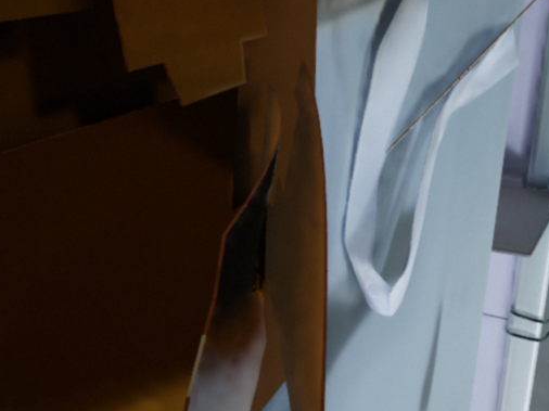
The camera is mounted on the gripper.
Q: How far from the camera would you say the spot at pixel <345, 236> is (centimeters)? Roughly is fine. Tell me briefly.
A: 30 centimetres from the camera.
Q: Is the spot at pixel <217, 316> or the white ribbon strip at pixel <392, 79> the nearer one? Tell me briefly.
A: the spot at pixel <217, 316>
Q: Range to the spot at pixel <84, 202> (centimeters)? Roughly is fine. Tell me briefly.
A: It's 13 centimetres away.
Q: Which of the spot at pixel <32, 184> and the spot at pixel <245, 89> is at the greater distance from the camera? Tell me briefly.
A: The spot at pixel <245, 89> is deeper.
